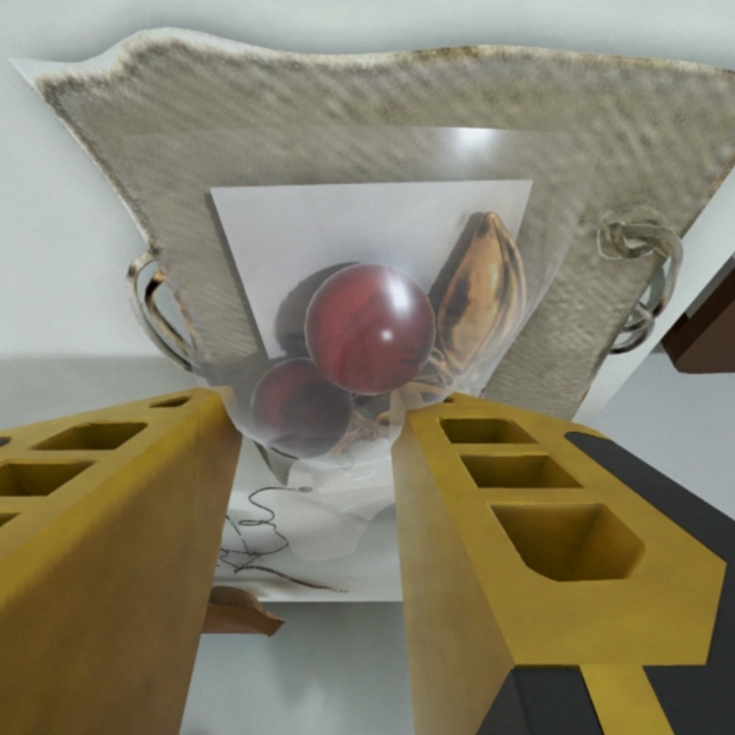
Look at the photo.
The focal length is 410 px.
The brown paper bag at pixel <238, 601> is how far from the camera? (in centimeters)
roughly 45.7 cm
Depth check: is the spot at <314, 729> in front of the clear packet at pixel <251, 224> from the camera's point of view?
no
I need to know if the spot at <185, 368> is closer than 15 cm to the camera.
yes
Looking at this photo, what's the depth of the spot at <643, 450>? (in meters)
roughly 0.668 m
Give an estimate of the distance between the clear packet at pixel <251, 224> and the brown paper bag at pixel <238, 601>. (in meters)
roughly 0.506 m
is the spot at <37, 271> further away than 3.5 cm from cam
yes
